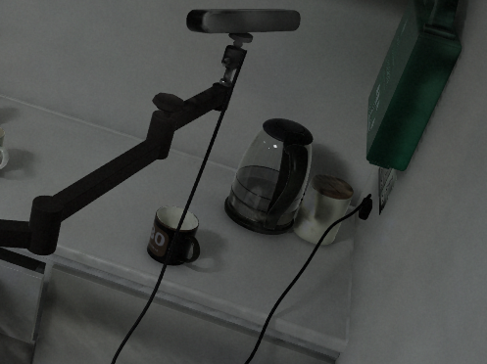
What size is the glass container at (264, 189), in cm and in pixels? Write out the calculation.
Actual span ≈ 23.8 cm
Edge pixels: (254, 221), (294, 121)
Apparent span = √((294 − 254)² + (221 − 121)²) = 108 px
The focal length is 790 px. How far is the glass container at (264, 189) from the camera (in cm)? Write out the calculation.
Distance from the camera = focal length × actual span ÷ apparent span = 790 × 23.8 ÷ 108 = 174.1 cm
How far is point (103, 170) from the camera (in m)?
0.91
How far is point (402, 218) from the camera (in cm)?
142.0
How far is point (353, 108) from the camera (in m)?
1.89
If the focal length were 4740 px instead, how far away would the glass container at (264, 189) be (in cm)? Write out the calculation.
Distance from the camera = focal length × actual span ÷ apparent span = 4740 × 23.8 ÷ 108 = 1044.6 cm
